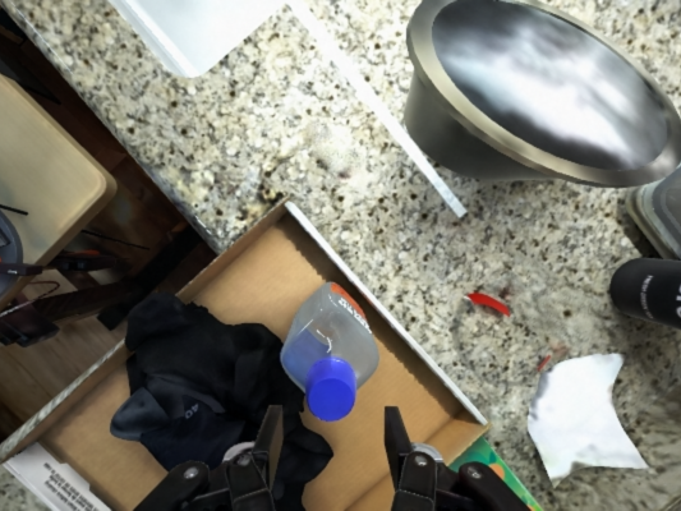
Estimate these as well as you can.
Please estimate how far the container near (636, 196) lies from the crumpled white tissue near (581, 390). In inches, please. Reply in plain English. My estimate is 9.0 inches.
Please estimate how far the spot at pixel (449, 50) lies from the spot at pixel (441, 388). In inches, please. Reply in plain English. My estimate is 13.2 inches.
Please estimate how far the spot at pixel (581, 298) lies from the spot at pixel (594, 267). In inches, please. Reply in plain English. My estimate is 1.5 inches.
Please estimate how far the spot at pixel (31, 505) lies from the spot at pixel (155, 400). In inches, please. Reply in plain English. My estimate is 9.3 inches.
